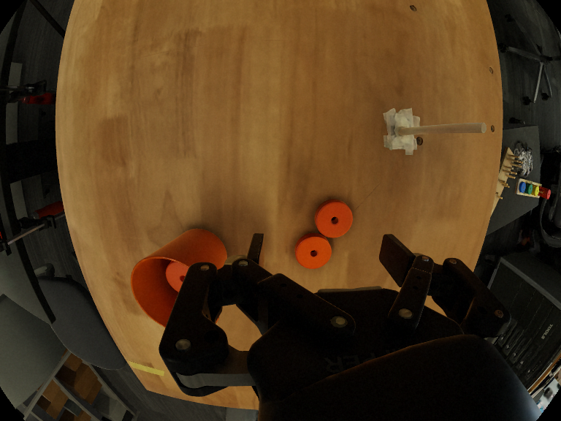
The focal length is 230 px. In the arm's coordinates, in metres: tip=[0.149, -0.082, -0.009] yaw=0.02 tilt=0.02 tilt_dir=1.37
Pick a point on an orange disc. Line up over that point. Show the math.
Orange disc: pixel (336, 225)
Where the gripper would land: (312, 214)
Gap right in the image ~ 0.022 m
Gap up in the image ~ -0.007 m
Image right, in the arm's axes = (cos(yaw), sin(yaw)) = (cos(0.02), sin(0.02)) = (1.000, 0.020)
Image up, in the arm's axes = (-sin(yaw), cos(yaw)) = (-0.020, 1.000)
Move = gap right * image right + gap up * image up = 0.022 * (1.000, 0.020) + (-0.007) * (-0.020, 1.000) = (0.022, -0.007) m
Target = tip + move = (0.149, -0.082) + (0.022, -0.007) = (0.171, -0.089) m
Length of the move = sqrt(0.022**2 + (-0.007)**2) = 0.023 m
Already lined up (within 0.02 m)? 0.023 >= 0.02, so no
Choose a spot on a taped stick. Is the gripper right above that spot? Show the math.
Taped stick: pixel (397, 136)
Where the gripper would land: (312, 214)
Gap right in the image ~ 0.082 m
Gap up in the image ~ 0.082 m
Image right, in the arm's axes = (cos(yaw), sin(yaw)) = (cos(0.02), sin(0.02)) = (1.000, 0.020)
Image up, in the arm's axes = (-sin(yaw), cos(yaw)) = (-0.020, 1.000)
Move = gap right * image right + gap up * image up = 0.082 * (1.000, 0.020) + 0.082 * (-0.020, 1.000) = (0.080, 0.084) m
Target = tip + move = (0.149, -0.082) + (0.080, 0.084) = (0.229, 0.002) m
Length of the move = sqrt(0.080**2 + 0.084**2) = 0.116 m
Lined up (within 0.02 m)? 0.116 >= 0.02, so no
